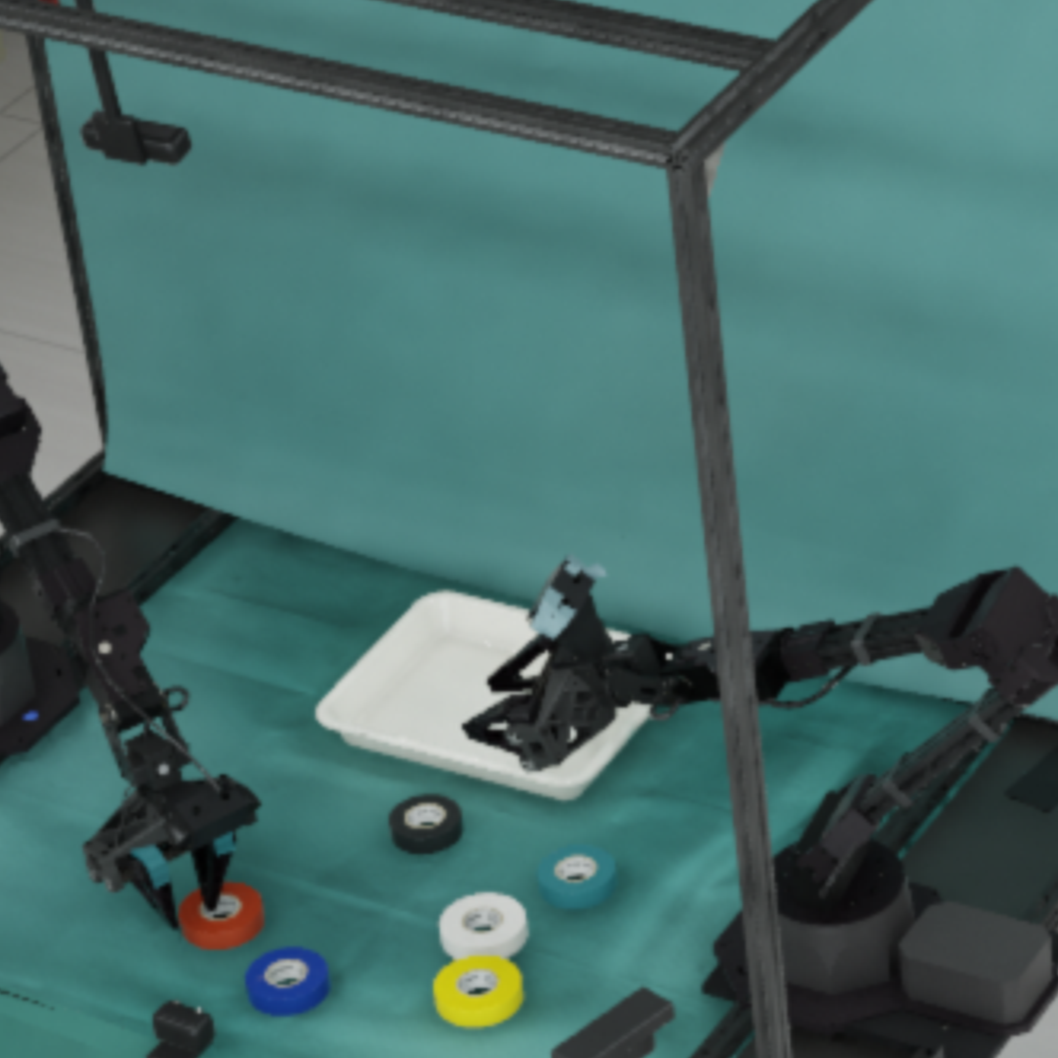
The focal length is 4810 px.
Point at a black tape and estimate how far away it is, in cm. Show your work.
Location: (447, 811)
Opposite edges: (389, 823), (461, 823)
Apparent size = 461 - 389 = 72 px
Real size: about 6.6 cm
Depth = focal length * real size / apparent size = 4810 * 6.6 / 72 = 440.9 cm
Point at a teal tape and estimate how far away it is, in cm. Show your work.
Location: (562, 865)
Opposite edges: (536, 876), (618, 876)
Apparent size = 618 - 536 = 82 px
Real size: about 7.4 cm
Depth = focal length * real size / apparent size = 4810 * 7.4 / 82 = 434.1 cm
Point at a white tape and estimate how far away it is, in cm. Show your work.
Location: (460, 913)
Opposite edges: (440, 925), (525, 925)
Apparent size = 525 - 440 = 85 px
Real size: about 7.5 cm
Depth = focal length * real size / apparent size = 4810 * 7.5 / 85 = 424.4 cm
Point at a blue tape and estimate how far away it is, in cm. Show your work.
Location: (313, 989)
Opposite edges: (245, 981), (331, 981)
Apparent size = 331 - 245 = 86 px
Real size: about 7.6 cm
Depth = focal length * real size / apparent size = 4810 * 7.6 / 86 = 425.1 cm
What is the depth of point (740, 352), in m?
4.387
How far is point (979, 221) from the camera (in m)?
4.155
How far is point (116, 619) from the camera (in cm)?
418.4
